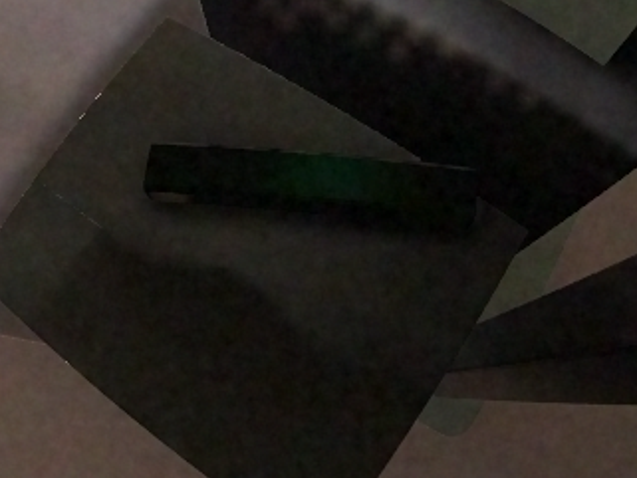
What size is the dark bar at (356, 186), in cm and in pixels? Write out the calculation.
Real size ≈ 11.2 cm
Edges: (147, 168), (476, 197)
Size in pixels = sqrt((476 - 147)^2 + (197 - 168)^2) = 330 px
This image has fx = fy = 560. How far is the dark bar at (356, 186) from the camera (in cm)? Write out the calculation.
Distance from the camera = focal length * real size / size in pixels = 560 * 11.2 / 330 = 19.0 cm
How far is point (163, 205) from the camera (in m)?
0.20
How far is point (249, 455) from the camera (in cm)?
18.0
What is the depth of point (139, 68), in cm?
21.1
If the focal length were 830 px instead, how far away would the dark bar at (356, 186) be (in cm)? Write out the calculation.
Distance from the camera = focal length * real size / size in pixels = 830 * 11.2 / 330 = 28.2 cm
